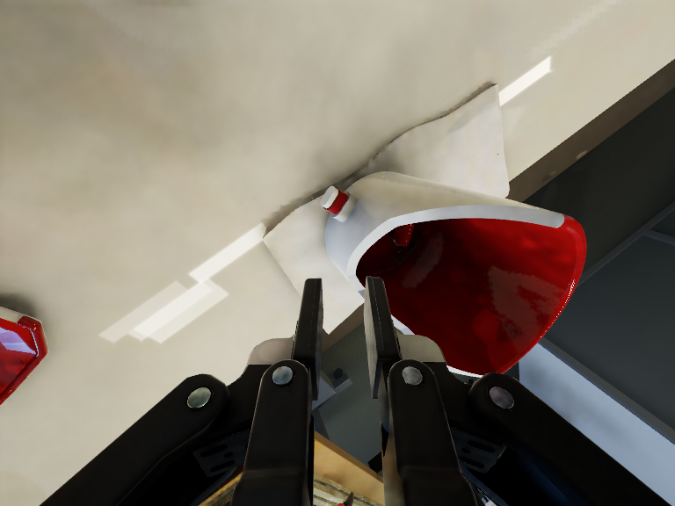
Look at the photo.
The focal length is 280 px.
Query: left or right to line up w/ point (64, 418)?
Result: Left.
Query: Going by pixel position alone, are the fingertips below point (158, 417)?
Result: No.
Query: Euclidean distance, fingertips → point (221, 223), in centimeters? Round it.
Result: 9 cm.
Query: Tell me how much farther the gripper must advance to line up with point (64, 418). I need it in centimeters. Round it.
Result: 1 cm.
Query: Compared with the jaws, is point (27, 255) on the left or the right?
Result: Left.
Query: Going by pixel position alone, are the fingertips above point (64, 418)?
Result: Yes.
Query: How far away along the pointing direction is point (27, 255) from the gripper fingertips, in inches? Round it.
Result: 1 in.
